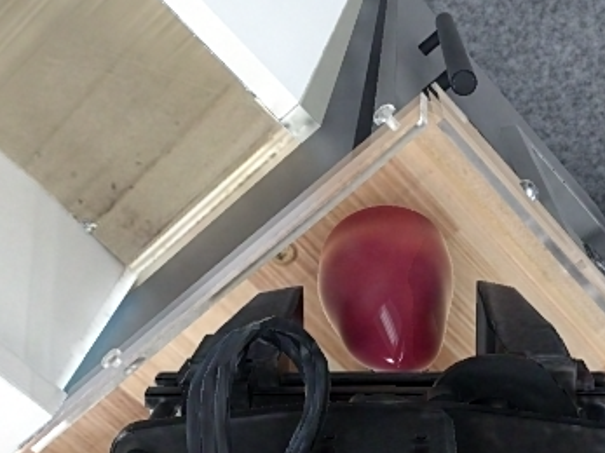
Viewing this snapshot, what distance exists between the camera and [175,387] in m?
0.171

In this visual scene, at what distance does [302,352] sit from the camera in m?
0.122

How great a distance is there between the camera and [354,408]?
0.144 metres

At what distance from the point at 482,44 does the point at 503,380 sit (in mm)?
689

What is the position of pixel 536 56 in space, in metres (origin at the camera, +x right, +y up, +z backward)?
(0.245, 0.179, -0.783)

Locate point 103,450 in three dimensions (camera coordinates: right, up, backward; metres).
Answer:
(-0.067, -0.076, -0.276)

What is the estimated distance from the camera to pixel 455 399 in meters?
0.148

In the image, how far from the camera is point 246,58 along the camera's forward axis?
332 millimetres

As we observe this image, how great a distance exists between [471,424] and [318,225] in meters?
0.101

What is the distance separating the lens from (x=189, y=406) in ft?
0.331

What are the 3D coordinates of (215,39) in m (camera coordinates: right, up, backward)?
(-0.036, 0.079, -0.330)

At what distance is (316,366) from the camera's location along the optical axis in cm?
12.1

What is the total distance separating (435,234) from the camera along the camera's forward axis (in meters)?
0.220

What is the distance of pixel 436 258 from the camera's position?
8.31 inches
